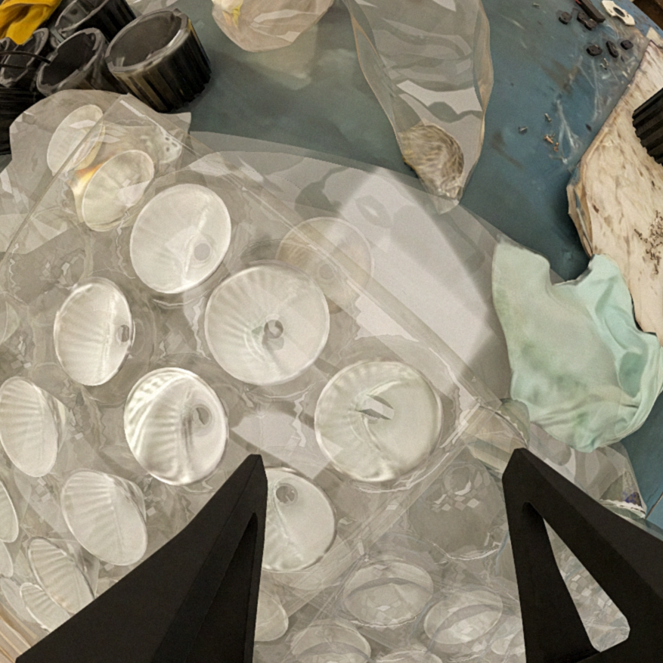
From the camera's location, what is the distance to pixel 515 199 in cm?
20.1

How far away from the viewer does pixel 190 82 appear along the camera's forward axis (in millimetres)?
196

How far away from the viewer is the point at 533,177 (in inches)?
7.91

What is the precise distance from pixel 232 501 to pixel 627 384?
0.226 metres

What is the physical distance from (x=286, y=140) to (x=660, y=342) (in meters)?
0.300

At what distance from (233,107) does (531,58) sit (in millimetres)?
235

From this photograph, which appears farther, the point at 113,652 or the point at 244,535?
the point at 244,535

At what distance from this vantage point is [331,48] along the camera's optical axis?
20.8 centimetres

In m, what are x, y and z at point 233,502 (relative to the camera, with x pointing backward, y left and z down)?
(-0.066, 0.020, 0.034)

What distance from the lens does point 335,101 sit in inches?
8.14

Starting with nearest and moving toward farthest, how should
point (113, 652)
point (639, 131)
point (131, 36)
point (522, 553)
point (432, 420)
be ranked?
point (113, 652)
point (522, 553)
point (432, 420)
point (131, 36)
point (639, 131)

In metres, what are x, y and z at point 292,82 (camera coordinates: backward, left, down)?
(-0.208, 0.028, -0.171)

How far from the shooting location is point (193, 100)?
21.1 cm

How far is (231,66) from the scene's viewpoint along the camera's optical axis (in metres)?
0.210

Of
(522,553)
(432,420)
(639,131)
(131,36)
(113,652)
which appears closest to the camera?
(113,652)

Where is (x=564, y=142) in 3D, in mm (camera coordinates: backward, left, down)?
(-200, -166, -139)

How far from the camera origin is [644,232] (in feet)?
0.633

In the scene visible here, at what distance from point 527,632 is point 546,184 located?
244 millimetres

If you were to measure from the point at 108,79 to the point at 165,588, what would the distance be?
304 mm

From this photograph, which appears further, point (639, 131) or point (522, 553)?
point (639, 131)

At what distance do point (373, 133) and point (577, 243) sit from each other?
0.152m

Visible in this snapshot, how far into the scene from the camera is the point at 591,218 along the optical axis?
19.0cm

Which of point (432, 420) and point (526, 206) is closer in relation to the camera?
point (432, 420)
